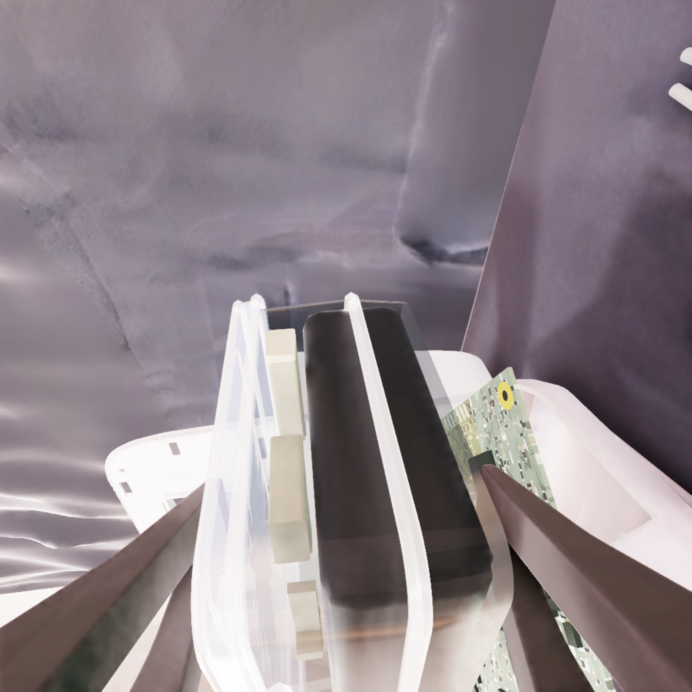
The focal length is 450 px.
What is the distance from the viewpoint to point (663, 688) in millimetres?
47

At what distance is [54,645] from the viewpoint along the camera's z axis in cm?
5.4

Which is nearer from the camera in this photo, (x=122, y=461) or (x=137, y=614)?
(x=137, y=614)

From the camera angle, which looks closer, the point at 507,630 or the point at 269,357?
the point at 507,630

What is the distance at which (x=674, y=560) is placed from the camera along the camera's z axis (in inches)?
5.65

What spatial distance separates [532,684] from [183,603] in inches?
2.65

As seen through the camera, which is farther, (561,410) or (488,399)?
(561,410)

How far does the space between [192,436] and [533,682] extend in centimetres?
21.0

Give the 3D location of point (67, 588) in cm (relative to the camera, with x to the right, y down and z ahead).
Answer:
(-4.0, 3.5, 6.5)

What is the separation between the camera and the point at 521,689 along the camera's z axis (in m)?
0.085

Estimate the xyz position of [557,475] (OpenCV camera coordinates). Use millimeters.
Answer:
(118, 72, 253)

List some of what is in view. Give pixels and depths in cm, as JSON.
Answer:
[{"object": "clear plastic box", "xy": [315, 590], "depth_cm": 7.8}]

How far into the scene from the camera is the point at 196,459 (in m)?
0.266

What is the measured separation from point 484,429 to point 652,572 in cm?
11.8

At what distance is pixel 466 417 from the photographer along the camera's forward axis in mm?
194

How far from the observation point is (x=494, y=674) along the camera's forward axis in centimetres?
19.7

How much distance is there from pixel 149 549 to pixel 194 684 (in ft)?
0.116

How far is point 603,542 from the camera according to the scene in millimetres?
69
